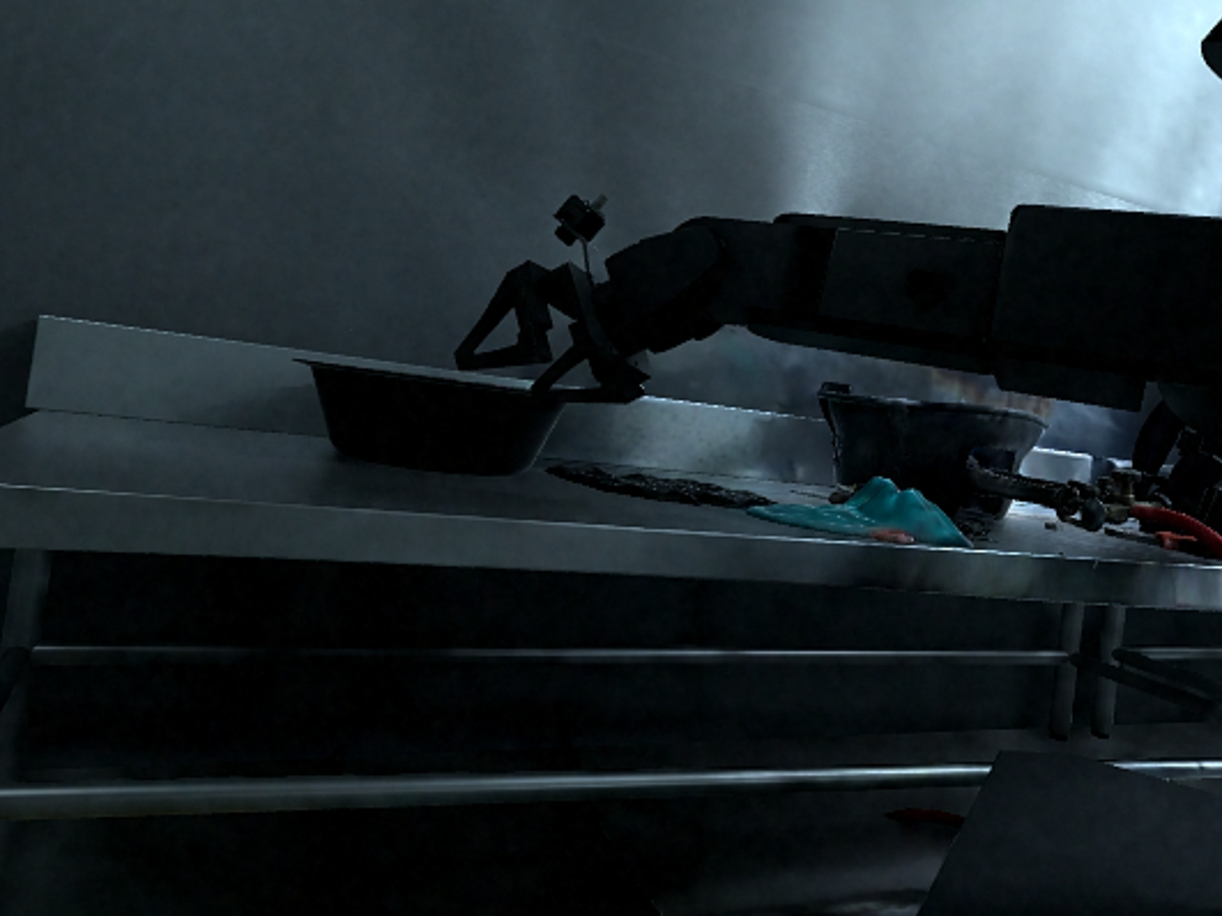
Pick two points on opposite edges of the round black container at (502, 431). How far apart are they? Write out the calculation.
True size ~ 25.8 cm
Edges: (322, 409), (547, 438)
Size in pixels = sqrt((547 - 322)**2 + (438 - 409)**2) = 227 px
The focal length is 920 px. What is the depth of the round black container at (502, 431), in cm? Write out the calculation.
Depth = focal length * true size / size in pixels = 920 * 25.8 / 227 = 104.6 cm
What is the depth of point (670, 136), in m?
1.498
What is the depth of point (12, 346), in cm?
113.1
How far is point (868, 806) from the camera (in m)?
1.365
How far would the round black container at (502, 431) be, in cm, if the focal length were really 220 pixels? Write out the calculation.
Depth = focal length * true size / size in pixels = 220 * 25.8 / 227 = 25.0 cm
